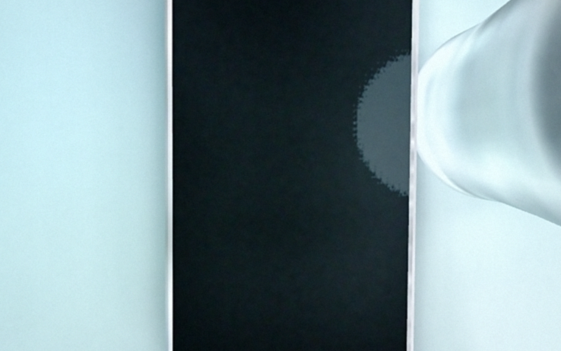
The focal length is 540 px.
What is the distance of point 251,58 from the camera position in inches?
6.33

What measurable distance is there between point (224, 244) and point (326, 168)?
3.8 centimetres

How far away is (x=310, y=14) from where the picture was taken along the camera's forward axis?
0.527 ft

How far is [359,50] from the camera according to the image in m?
0.162

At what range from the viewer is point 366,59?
6.37 inches

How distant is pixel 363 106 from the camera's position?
16.2 centimetres

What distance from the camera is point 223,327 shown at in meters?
0.164

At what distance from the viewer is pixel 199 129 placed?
16.1 cm

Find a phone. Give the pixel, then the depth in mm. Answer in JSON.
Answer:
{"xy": [305, 39], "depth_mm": 161}

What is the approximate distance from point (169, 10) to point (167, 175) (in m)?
0.049

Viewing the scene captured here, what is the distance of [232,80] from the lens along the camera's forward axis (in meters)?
0.161

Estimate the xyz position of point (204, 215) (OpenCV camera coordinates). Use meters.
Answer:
(-0.023, 0.012, 0.162)

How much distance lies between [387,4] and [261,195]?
0.068 meters

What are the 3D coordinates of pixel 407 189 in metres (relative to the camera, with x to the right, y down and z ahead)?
(0.038, 0.004, 0.164)

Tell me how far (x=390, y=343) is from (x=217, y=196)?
6.9 centimetres
